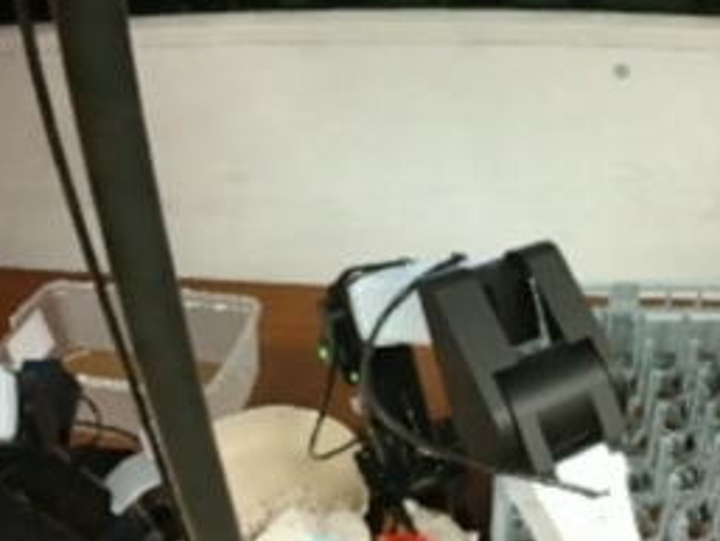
(1) Give me the depth of the spot at <544, 200>. In centimeters, please. Tell me briefly.
Solution: The spot at <544, 200> sits 113.6 cm from the camera.
(2) Estimate how far from the lens the spot at <500, 93> is. In centimeters, please. Tell me briefly.
Solution: The depth of the spot at <500, 93> is 107.0 cm.
(3) The spot at <544, 65> — depth? In centimeters, please. Tell me briefly.
Solution: The spot at <544, 65> has a depth from the camera of 103.9 cm.
